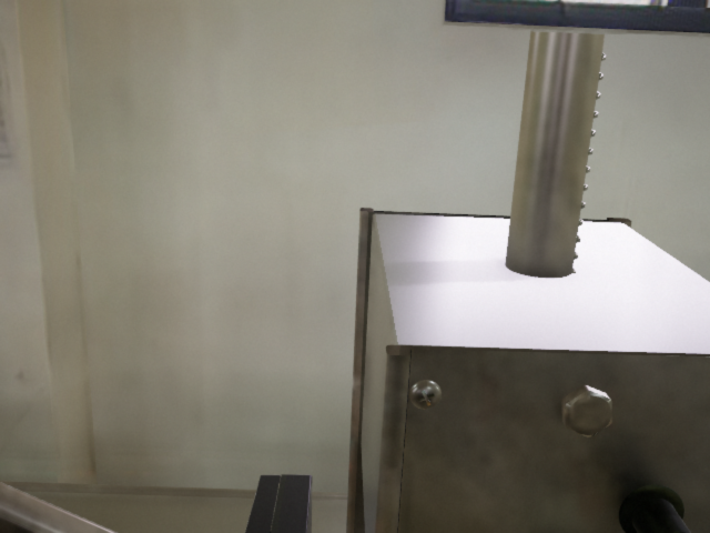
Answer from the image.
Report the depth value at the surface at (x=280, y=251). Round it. From where the picture was taken, the surface at (x=280, y=251) is about 2.1 meters away.
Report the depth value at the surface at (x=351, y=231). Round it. From where the picture was taken, the surface at (x=351, y=231) is about 2.1 meters away.
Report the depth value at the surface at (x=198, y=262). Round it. From where the picture was taken, the surface at (x=198, y=262) is about 2.1 meters away.
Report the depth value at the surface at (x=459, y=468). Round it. From where the picture was taken, the surface at (x=459, y=468) is about 0.2 meters away.
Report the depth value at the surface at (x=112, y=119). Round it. From where the picture was taken, the surface at (x=112, y=119) is about 2.0 meters away.
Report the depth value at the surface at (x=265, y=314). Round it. From where the picture was taken, the surface at (x=265, y=314) is about 2.1 meters away.
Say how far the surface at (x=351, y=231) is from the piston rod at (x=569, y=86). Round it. Straight-line distance, the surface at (x=351, y=231) to the piston rod at (x=569, y=86): 1.8 meters.
